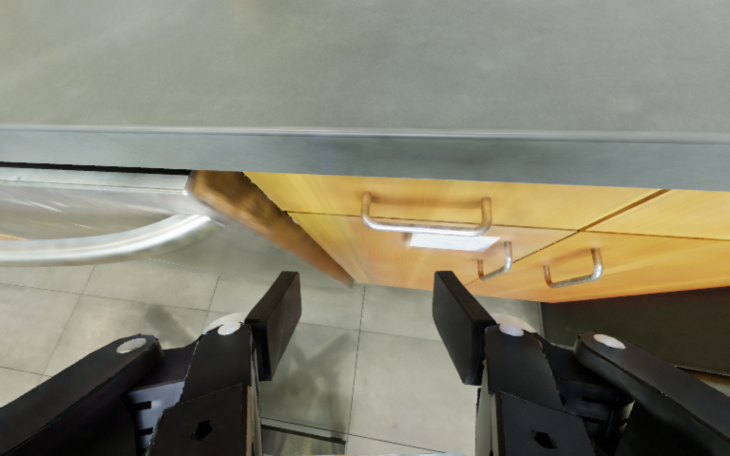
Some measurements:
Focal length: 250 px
Q1. Guess how far the cabinet door located at (668, 263) is from the lens. Use a full sentence.
A1. The cabinet door located at (668, 263) lies at roughly 0.292 meters from the camera.

Q2. Quick one: depth of the surface at (99, 41)? Use a full sentence.
A2. The range from the camera to the surface at (99, 41) is 0.152 meters.

Q3. Could you work out the distance between the surface at (77, 222) and the surface at (99, 41)? Use a full sentence.
A3. Going straight from the surface at (77, 222) to the surface at (99, 41) covers 0.235 meters.

Q4. Which is at a greater distance from the camera, the surface at (614, 161) or the surface at (373, 246)? Use a full sentence.
A4. Between the surface at (373, 246) and the surface at (614, 161), the one that lies farther from the camera is the surface at (373, 246).

Q5. How much distance separates the camera from the surface at (196, 92)? Use a full sentence.
A5. The depth of the surface at (196, 92) is 0.126 meters.

Q6. What is the depth value of the surface at (442, 168)? Use a full sentence.
A6. The estimated depth of the surface at (442, 168) from the camera is 0.123 meters.

Q7. How far is the surface at (492, 44) from me, looking through this camera? Use a full sentence.
A7. The camera is separated from the surface at (492, 44) by 0.115 meters.

